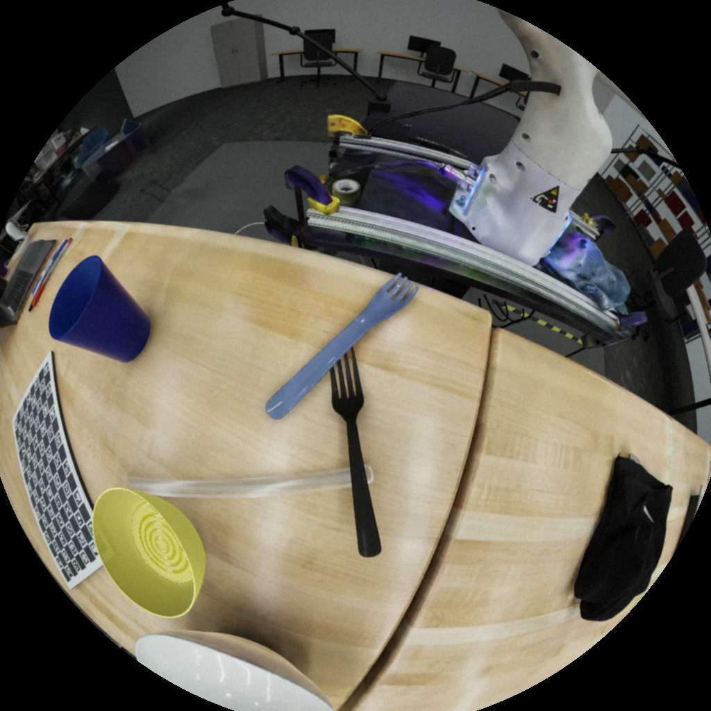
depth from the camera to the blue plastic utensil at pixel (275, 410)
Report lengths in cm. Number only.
19.5
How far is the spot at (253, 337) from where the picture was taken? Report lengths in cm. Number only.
21.8
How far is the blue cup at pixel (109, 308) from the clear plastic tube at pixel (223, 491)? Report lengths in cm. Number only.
18.0
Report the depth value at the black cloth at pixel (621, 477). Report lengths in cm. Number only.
16.9
